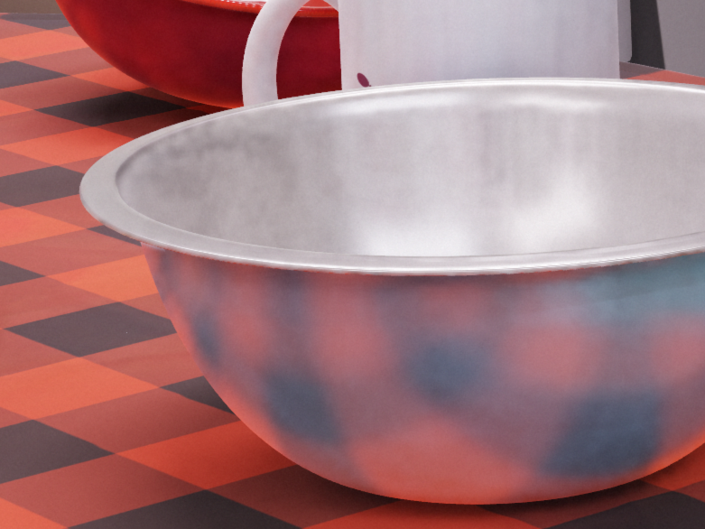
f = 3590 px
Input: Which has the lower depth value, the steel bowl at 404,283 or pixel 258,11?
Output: The steel bowl at 404,283
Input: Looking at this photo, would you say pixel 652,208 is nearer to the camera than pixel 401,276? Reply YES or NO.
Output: NO
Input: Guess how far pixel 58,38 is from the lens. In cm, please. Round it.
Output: About 144 centimetres
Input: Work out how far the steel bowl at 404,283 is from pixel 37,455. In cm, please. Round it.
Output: About 15 centimetres
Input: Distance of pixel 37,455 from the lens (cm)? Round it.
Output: About 92 centimetres
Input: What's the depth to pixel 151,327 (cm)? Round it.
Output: About 103 centimetres
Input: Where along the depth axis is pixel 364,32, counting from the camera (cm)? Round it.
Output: About 104 centimetres
